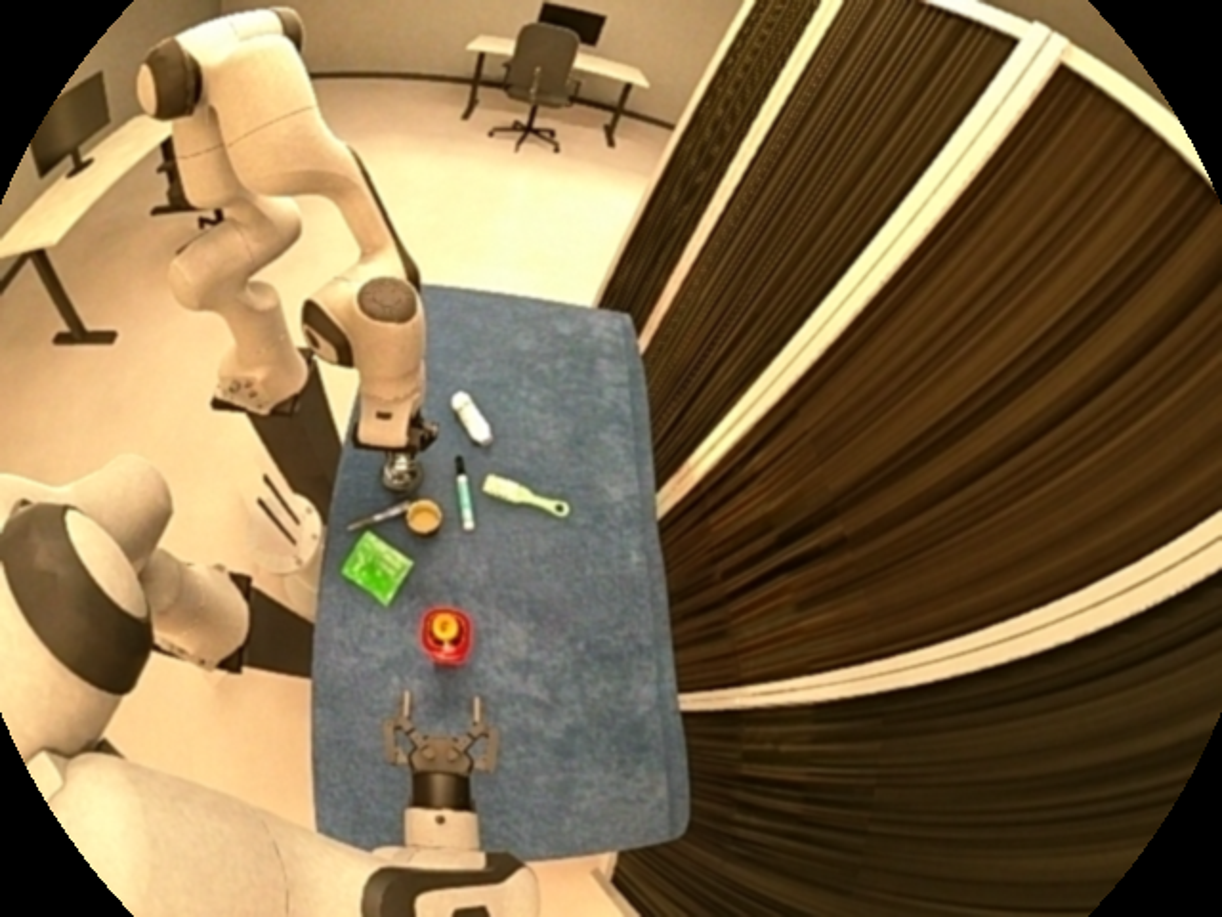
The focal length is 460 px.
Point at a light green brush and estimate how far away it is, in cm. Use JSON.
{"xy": [501, 490], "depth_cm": 80.8}
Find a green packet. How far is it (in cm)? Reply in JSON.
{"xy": [367, 554], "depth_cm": 68.7}
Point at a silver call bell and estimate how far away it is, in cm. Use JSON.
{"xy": [396, 478], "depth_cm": 74.2}
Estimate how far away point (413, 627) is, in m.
0.662
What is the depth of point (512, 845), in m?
0.527
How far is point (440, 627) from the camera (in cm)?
48.5
